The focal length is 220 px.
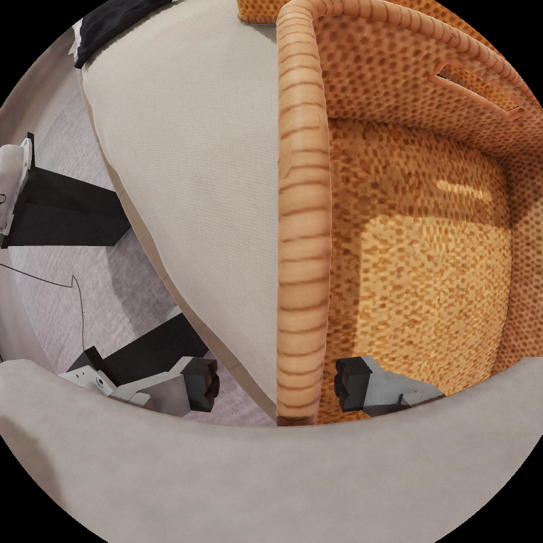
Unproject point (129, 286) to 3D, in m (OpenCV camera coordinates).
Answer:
(-0.513, 0.055, 0.673)

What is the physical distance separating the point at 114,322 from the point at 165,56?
862mm

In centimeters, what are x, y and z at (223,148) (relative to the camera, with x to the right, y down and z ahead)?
(-4.4, -11.5, 17.7)

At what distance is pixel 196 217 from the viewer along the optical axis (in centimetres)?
20.2

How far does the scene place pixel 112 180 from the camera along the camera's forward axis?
402mm

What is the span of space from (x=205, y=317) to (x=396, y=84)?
0.307 meters

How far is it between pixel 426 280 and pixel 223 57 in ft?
1.013

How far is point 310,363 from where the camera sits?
0.172 feet

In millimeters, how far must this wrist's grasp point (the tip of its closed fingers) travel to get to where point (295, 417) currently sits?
33

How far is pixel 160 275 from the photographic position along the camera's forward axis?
41.2 centimetres

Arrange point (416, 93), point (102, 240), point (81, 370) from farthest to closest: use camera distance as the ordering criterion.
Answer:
point (102, 240)
point (81, 370)
point (416, 93)

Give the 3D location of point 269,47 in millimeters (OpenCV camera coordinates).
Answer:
(-3, -244, 148)

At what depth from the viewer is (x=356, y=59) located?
0.078 m

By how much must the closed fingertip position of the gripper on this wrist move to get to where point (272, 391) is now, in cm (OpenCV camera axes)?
(-0.1, 12.9, 19.6)

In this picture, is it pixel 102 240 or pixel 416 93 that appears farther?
pixel 102 240

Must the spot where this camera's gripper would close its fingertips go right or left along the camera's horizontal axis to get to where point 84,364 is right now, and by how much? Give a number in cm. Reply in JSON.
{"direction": "left", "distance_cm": 25.3}

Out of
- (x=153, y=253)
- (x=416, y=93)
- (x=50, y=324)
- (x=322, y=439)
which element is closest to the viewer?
(x=322, y=439)

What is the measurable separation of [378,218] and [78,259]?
3.469 feet

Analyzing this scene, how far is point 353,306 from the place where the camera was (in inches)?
6.55

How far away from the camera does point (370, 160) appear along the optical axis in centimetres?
15.2

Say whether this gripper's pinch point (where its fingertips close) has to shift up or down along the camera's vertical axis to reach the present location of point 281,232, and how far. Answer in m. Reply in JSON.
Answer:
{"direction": "up", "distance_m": 0.053}

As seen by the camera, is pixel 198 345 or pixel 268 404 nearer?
pixel 268 404

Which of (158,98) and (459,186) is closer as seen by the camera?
(459,186)

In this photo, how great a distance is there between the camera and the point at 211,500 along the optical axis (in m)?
0.017

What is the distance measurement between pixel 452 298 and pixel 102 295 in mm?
1003

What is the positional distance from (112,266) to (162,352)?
47.1cm

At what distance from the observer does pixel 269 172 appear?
177 mm
